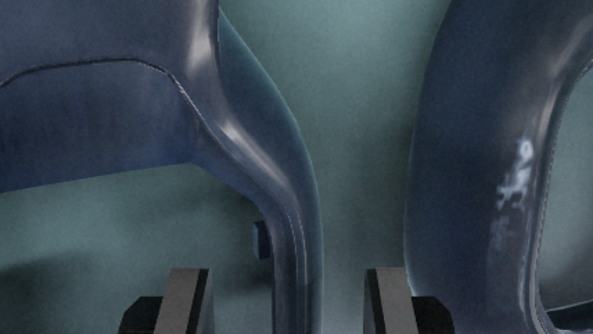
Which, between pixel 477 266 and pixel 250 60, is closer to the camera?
pixel 250 60

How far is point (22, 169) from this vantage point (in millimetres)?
149

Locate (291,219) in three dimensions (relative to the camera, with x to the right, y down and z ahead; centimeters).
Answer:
(-0.1, 0.9, 16.7)

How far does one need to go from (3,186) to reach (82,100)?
0.056 feet

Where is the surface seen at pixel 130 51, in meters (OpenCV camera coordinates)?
(-0.025, -0.017, 0.151)

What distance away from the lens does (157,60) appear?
15.3 cm

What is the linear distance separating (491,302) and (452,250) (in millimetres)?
13

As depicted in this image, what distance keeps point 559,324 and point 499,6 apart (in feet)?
0.297

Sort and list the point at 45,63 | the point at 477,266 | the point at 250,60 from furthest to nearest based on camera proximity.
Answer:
1. the point at 477,266
2. the point at 250,60
3. the point at 45,63

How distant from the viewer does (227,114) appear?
0.157m

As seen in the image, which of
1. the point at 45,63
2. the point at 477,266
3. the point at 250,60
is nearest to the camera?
the point at 45,63

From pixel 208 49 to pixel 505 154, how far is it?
6.2cm

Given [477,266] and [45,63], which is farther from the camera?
[477,266]

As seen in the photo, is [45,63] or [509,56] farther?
[509,56]

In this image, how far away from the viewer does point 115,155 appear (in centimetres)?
15.4

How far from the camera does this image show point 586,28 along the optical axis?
178 millimetres

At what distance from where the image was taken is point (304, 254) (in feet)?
0.560

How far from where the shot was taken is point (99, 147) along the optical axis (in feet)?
0.501

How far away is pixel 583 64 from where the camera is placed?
17.8cm

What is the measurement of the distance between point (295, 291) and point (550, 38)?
6.3 cm

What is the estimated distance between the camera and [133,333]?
165 mm

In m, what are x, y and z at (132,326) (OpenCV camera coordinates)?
(-0.027, 0.026, 0.167)

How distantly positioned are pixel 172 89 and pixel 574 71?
7.2 cm
